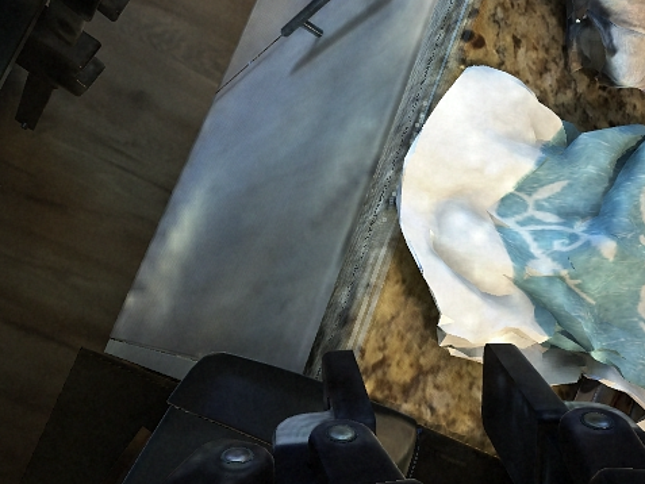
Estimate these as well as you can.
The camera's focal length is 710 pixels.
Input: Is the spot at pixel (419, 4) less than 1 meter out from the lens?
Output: Yes.
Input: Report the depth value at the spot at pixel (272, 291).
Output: Approx. 0.525 meters.
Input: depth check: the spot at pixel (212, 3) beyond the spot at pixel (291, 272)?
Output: Yes.
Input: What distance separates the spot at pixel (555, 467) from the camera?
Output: Approx. 0.128 meters.
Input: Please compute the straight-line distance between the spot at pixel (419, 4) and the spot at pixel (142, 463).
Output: Approx. 0.372 meters.
